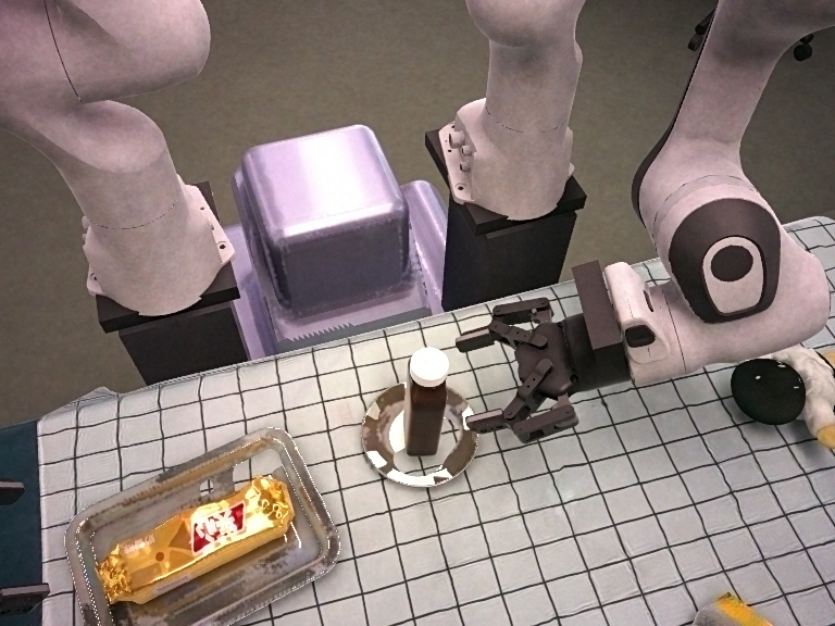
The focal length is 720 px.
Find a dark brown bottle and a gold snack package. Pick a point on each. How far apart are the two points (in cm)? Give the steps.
Dark brown bottle: at (428, 400), depth ≈ 70.1 cm
Gold snack package: at (145, 567), depth ≈ 67.7 cm
Gap across the image ≈ 31.0 cm
Depth gap = 70.1 − 67.7 = 2.4 cm
Straight-line distance = √(gap across the image² + depth gap²) = √(31.0² + 2.4²) = 31.1 cm
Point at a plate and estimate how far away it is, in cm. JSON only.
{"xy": [387, 427], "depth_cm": 82.1}
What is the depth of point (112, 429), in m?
0.815
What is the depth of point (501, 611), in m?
0.709
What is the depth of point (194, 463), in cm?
77.4
